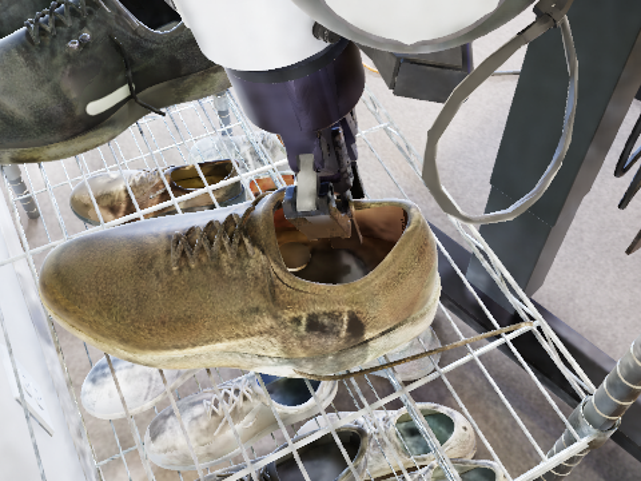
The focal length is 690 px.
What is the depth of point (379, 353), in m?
0.506
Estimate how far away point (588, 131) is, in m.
0.685
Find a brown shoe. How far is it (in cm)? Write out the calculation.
Position in the image: (210, 293)
Edges: (41, 264), (440, 292)
Apparent size = √((440 − 41)² + (292 − 264)²) = 400 px
Real size ≈ 28.0 cm
Distance = focal length × real size ÷ apparent size = 690 × 28.0 ÷ 400 = 48.3 cm
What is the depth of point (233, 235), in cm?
45.9
